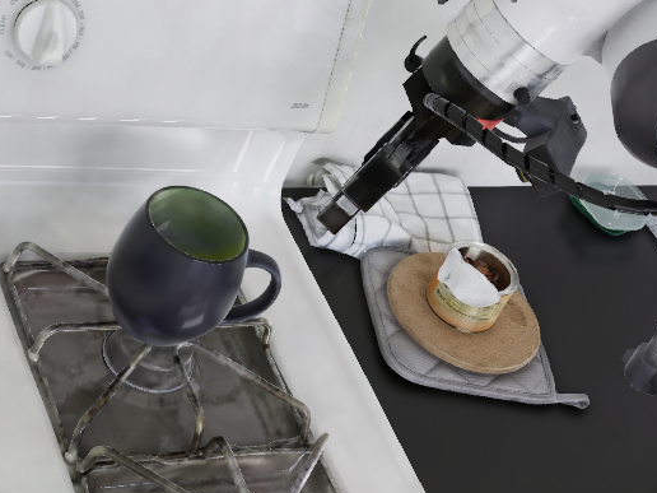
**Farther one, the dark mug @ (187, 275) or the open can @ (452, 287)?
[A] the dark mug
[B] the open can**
[B]

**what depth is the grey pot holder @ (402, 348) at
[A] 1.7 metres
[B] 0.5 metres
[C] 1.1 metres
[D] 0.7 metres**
[A]

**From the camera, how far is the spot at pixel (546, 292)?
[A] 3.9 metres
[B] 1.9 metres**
[B]

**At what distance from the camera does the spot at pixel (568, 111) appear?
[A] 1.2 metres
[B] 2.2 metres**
[A]

